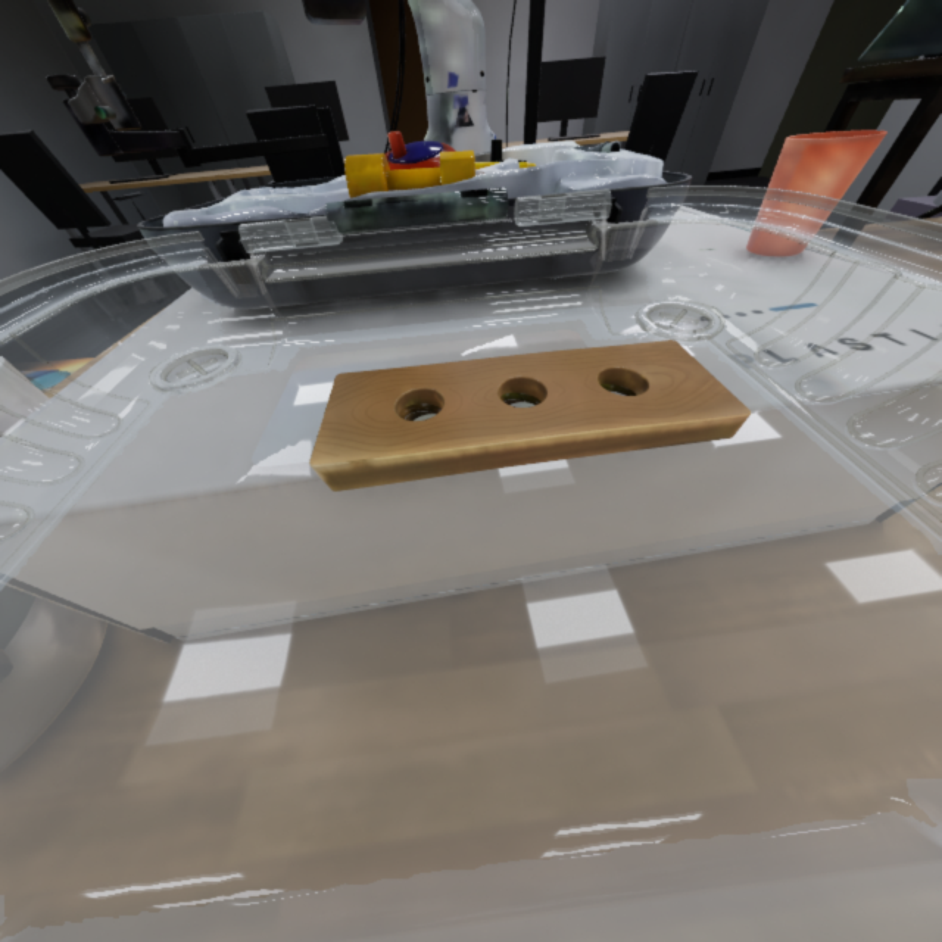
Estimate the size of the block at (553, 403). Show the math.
Physical span ≈ 11.4 cm
Edges: (318, 435), (718, 381)
Apparent span = √((718 - 318)² + (435 - 381)²) = 404 px
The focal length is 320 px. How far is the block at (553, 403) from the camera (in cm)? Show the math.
Distance from the camera = focal length × physical span / apparent span = 320 × 11.4 / 404 = 9.0 cm
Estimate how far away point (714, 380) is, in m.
0.094
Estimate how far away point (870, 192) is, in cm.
47.3
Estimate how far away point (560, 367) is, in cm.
10.2
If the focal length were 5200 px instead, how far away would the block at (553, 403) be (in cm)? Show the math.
Distance from the camera = focal length × physical span / apparent span = 5200 × 11.4 / 404 = 146.7 cm
